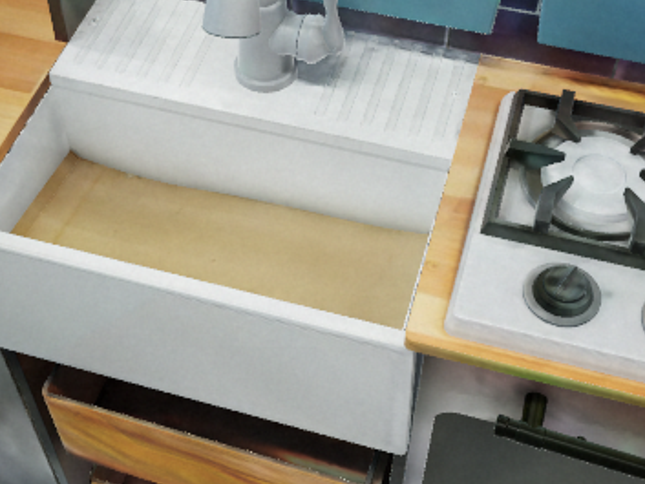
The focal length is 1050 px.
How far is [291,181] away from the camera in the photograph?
0.845 metres

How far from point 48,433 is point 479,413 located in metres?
0.447

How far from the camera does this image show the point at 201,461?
0.926 meters

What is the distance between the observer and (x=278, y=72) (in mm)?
802

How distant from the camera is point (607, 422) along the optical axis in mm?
718

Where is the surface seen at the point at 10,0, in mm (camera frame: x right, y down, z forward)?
(-263, -203, 876)

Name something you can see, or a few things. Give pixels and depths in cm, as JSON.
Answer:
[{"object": "gray faucet", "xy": [236, 2], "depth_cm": 64.2}]

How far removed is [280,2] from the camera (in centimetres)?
76.2

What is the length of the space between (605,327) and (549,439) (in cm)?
8.7

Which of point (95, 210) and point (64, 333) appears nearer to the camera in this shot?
point (64, 333)

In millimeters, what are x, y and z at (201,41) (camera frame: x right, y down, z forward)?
(-98, -163, 847)

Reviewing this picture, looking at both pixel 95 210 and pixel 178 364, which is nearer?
pixel 178 364

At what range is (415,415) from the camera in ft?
2.562

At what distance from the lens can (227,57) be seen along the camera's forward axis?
2.742ft

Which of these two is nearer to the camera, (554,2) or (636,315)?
(636,315)

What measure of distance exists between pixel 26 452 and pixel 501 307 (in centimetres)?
58.0

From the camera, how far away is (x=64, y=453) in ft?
3.444

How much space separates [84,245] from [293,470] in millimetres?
256
